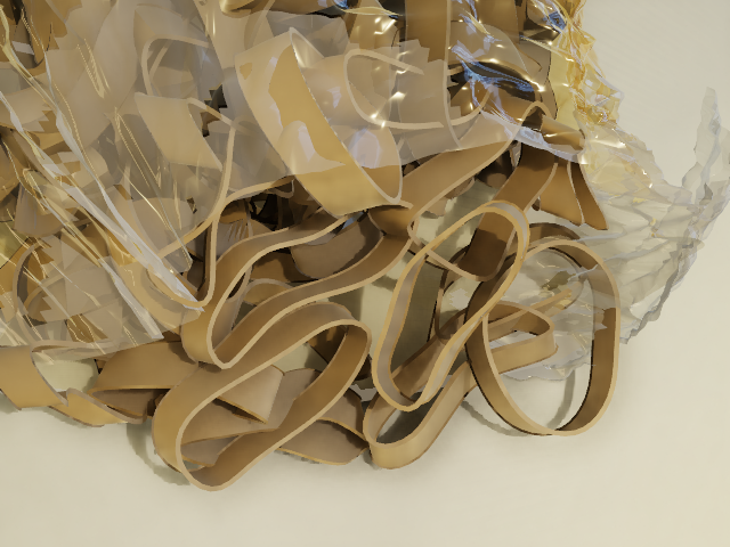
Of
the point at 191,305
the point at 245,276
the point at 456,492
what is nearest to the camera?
the point at 191,305

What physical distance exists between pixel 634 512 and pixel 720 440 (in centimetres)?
2.8

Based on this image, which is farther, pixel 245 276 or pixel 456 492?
pixel 456 492

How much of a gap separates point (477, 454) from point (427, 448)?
0.01m

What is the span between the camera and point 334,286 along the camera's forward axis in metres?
0.23

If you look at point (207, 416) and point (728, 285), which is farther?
point (728, 285)

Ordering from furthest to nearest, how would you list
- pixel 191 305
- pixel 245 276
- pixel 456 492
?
pixel 456 492, pixel 245 276, pixel 191 305

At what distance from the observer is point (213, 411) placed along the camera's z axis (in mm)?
241

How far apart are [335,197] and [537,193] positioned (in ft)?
0.19

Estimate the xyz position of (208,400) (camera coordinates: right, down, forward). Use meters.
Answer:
(-0.033, 0.026, 0.225)

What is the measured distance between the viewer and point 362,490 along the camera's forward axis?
260 mm

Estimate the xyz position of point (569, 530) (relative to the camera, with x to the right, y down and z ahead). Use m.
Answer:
(0.048, 0.060, 0.253)

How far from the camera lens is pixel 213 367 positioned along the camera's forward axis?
235 mm

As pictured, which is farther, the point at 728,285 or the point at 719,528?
the point at 728,285

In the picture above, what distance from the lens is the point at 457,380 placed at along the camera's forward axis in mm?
254

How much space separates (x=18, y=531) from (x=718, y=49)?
225 mm

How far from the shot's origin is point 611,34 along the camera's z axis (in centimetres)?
30.5

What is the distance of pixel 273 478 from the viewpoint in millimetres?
262

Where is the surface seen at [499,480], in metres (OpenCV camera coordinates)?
(0.032, 0.050, 0.259)

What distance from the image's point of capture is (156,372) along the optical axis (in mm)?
240

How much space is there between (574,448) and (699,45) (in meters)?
0.12

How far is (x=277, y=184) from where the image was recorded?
0.22m
